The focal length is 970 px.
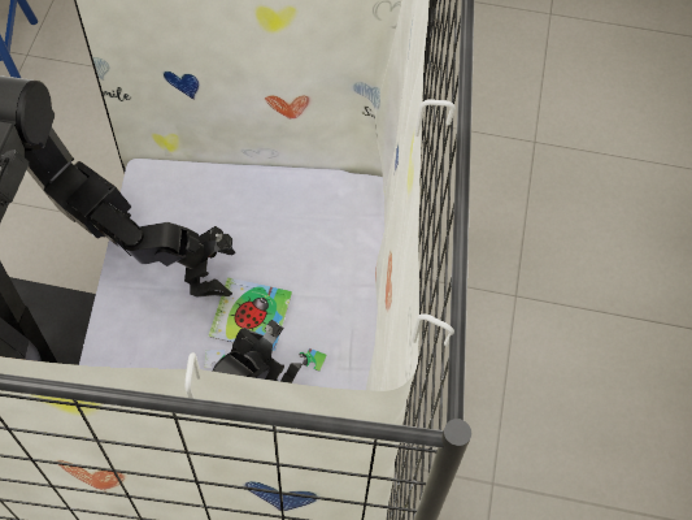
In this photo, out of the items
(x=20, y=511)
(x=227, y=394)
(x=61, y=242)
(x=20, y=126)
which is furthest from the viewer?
(x=61, y=242)

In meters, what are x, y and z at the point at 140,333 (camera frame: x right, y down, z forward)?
(-0.438, 0.157, 2.068)

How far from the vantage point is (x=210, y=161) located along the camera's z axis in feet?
7.54

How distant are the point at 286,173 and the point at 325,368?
0.51 m

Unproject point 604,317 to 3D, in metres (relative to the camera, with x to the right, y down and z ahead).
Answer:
(0.784, 0.175, 2.962)

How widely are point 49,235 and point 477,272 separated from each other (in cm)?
134.7

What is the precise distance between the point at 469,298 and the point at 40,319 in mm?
1259

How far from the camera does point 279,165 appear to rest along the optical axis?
90.43 inches

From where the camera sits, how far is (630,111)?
3368mm

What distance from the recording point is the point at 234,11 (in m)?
1.79

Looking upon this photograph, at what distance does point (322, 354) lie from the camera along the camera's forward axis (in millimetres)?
2054

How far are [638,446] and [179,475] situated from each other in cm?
199.6

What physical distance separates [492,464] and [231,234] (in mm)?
1055

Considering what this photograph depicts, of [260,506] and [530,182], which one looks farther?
[530,182]

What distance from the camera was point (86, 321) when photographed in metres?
2.63

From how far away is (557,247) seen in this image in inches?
121.34

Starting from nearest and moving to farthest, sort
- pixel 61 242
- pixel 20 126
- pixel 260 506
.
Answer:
pixel 260 506 < pixel 20 126 < pixel 61 242

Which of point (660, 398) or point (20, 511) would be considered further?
point (660, 398)

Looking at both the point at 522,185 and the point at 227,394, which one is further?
the point at 522,185

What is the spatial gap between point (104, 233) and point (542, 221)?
158.4 centimetres

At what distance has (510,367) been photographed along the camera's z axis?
2870mm

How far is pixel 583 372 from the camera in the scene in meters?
2.87

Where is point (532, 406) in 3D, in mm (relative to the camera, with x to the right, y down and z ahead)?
(539, 421, 2810)
